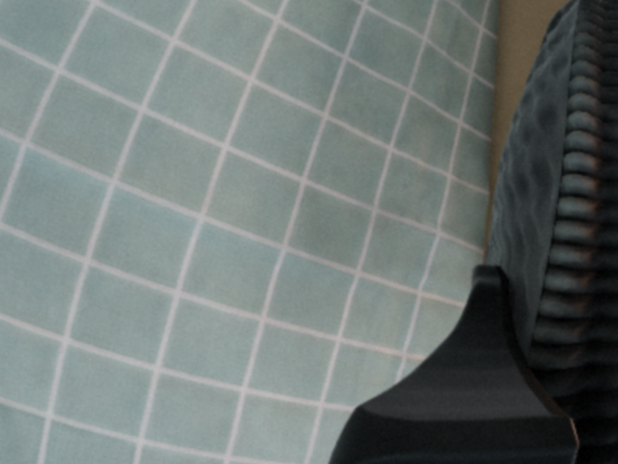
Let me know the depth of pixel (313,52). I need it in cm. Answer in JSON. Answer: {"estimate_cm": 28.6}
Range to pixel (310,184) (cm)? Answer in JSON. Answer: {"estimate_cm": 28.6}
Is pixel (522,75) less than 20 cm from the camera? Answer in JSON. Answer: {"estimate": false}
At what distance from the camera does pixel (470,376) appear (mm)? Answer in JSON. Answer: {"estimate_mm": 61}
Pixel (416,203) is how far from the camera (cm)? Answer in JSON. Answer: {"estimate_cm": 31.5}
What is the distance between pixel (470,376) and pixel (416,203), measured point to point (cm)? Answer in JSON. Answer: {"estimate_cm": 26.0}
